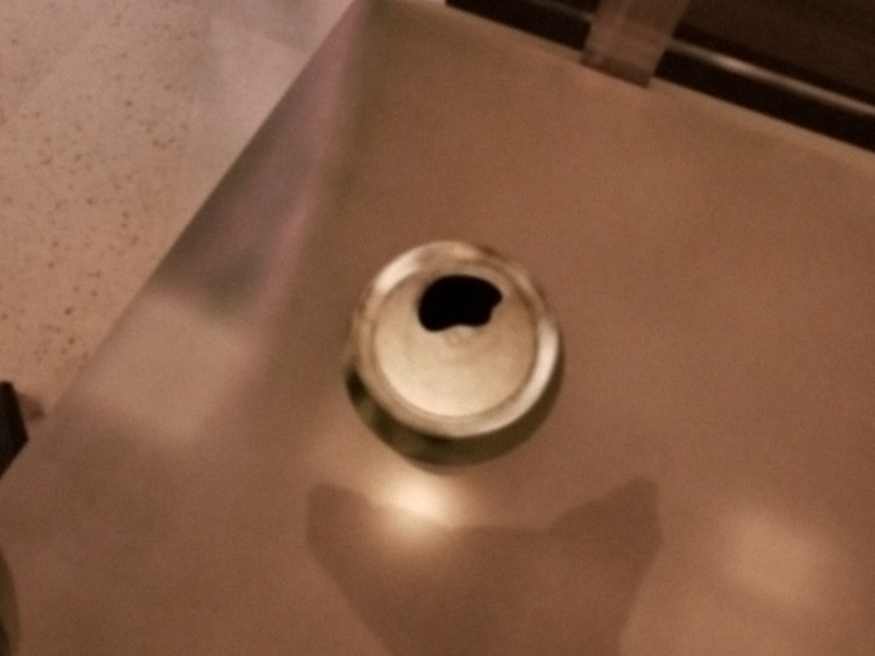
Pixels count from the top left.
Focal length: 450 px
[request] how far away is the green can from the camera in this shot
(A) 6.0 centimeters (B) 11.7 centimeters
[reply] B
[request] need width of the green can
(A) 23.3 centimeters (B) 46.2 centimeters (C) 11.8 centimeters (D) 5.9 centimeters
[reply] D
